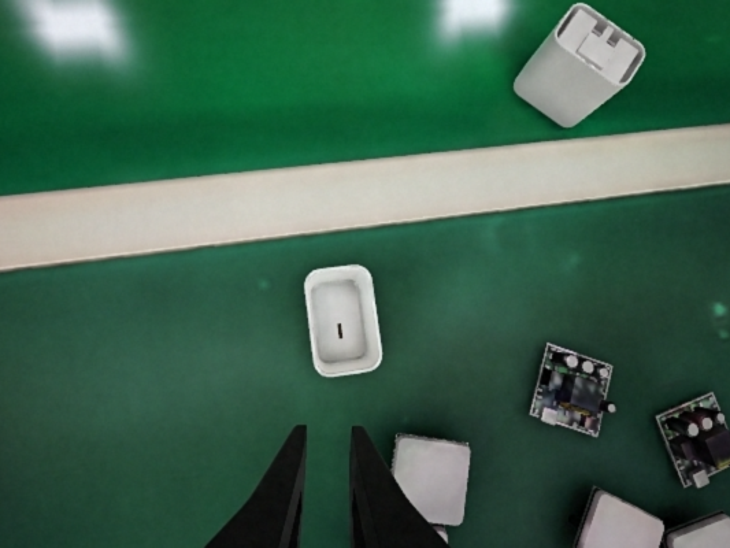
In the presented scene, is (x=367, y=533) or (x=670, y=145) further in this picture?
(x=670, y=145)

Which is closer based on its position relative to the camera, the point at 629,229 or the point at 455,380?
the point at 455,380

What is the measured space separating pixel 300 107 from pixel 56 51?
13.5 cm

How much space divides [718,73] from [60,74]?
0.400 metres

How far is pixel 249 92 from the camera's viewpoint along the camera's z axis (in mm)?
210

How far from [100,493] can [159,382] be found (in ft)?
0.184

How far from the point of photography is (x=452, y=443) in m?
0.179

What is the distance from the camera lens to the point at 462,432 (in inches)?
7.80

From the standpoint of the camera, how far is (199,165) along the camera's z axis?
20.1 cm

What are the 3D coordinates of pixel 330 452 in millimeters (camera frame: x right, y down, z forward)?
(-18, 91, 189)

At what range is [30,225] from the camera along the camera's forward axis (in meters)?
0.182

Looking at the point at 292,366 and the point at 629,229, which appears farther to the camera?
the point at 629,229

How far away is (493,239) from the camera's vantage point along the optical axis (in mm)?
215

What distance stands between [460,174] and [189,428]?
0.196 metres

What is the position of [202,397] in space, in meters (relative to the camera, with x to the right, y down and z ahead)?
(-0.082, 0.062, 0.185)

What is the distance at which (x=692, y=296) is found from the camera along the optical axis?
0.225 metres

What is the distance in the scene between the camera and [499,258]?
0.214 metres

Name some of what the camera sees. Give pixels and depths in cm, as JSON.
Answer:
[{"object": "white charger", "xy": [571, 73], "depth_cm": 19.6}, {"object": "circuit board", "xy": [569, 387], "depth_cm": 19.3}]
